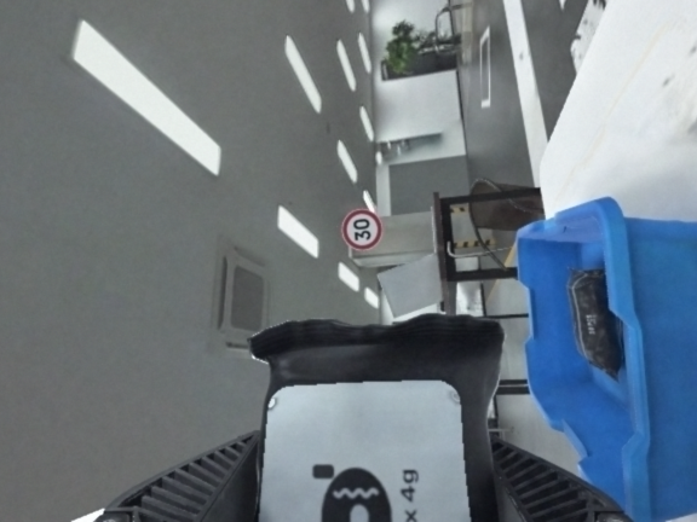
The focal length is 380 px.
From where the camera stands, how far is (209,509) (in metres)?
0.089

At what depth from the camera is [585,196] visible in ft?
1.518

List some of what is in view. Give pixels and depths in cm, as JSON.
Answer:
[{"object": "desk", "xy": [450, 288], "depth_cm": 143.7}, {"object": "black packet", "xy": [588, 322], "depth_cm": 39.5}]

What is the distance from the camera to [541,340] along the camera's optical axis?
513 mm

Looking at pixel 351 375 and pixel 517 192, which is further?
pixel 517 192

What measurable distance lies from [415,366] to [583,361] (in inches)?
19.69

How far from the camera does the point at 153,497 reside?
9.8 cm

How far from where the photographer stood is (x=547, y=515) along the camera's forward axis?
3.24 inches

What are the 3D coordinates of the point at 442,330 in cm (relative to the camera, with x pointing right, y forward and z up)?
(2.9, 11.4, -2.1)

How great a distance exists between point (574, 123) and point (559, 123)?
0.062 meters

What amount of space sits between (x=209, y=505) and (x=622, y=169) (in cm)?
43.5

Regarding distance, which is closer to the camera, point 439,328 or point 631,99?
point 439,328

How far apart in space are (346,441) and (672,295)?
25.0cm

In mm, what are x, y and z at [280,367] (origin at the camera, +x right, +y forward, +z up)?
(-20, 118, -33)

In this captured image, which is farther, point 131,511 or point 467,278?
point 467,278

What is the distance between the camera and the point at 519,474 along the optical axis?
0.098m

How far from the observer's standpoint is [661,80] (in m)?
0.286

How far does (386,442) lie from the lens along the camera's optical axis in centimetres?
9.9
